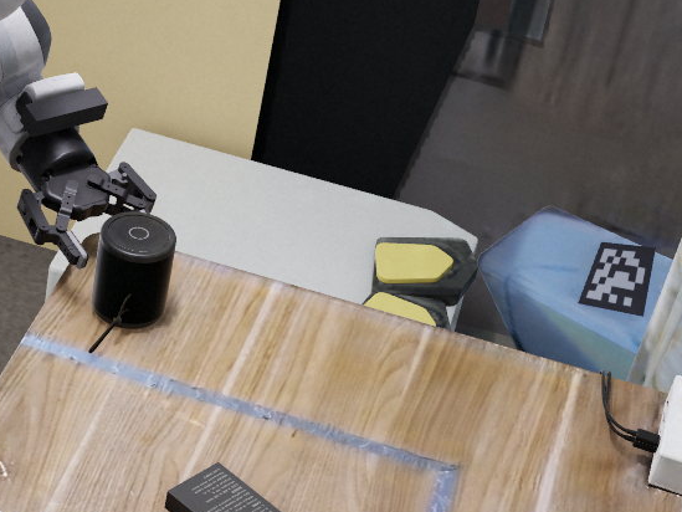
From where this photo was taken, how far away is the black speaker at (136, 276) (centimetres)? Tell me briefly.
Answer:
It's roughly 223 centimeters from the lens.
Could you check if the point at (554, 5) is closer to the camera than 600 centimeters?
Answer:
Yes.
Can you tell how much farther the camera is from the point at (490, 339) than from the point at (29, 215) (centimetres)? Tell me briefly.
Answer:
About 156 centimeters further away.
Could you work out the distance between the black speaker at (136, 276) and the point at (128, 81) (centimetres)? Tell me briefly.
Answer:
139 centimeters
Tell me whether the point at (262, 6) is closer to the camera than the point at (218, 305).
Answer:
No.
